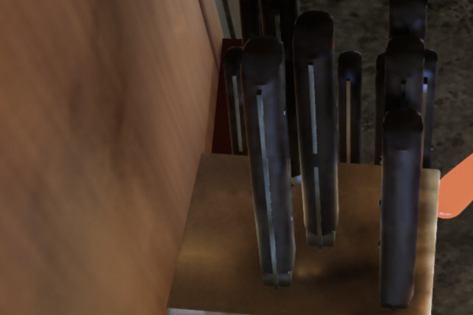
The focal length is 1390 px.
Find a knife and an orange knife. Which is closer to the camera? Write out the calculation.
Knife: at (396, 214), depth ≈ 51.0 cm
Orange knife: at (466, 188), depth ≈ 80.2 cm
Comparison: 51.0 < 80.2
Closer to the camera: knife
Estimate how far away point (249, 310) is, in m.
0.567
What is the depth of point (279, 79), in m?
0.478
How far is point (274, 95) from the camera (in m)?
0.479
